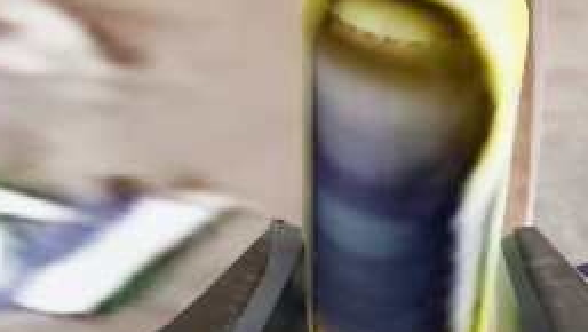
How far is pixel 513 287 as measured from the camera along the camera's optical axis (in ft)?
0.386

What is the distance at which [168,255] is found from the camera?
0.806ft

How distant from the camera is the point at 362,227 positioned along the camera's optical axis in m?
0.126

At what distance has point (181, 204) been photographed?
0.773 feet

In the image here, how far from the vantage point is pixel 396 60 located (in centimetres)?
11.2

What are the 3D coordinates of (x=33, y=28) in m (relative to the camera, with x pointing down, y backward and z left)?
(-0.024, -0.219, 0.046)

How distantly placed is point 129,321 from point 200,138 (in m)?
0.057

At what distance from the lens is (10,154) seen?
0.241 metres

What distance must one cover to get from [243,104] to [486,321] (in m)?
0.084

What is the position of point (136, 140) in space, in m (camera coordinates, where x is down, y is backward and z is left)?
(-0.005, -0.229, 0.029)

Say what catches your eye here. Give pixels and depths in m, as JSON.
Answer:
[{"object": "screwdriver", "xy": [428, 168], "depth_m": 0.119}]

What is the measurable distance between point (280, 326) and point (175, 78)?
0.354 feet

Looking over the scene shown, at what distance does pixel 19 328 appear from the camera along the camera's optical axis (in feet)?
0.900

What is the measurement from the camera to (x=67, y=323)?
26.8cm

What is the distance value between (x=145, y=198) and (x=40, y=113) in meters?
0.025
